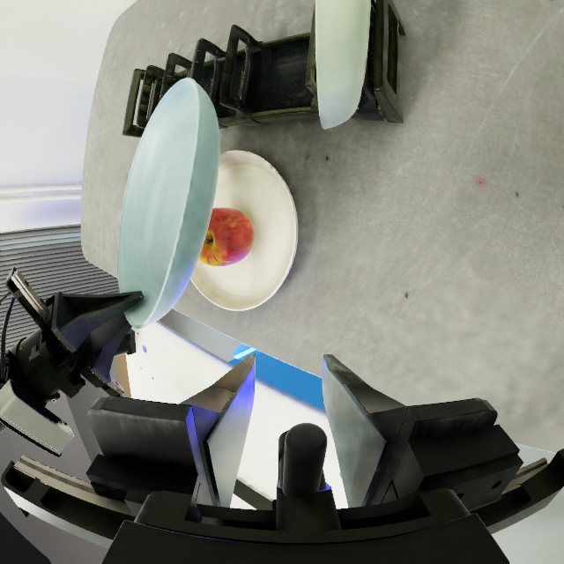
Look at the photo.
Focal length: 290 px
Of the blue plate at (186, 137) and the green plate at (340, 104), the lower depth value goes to the green plate.
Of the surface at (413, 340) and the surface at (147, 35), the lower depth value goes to the surface at (413, 340).
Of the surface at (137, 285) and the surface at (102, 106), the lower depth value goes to the surface at (137, 285).
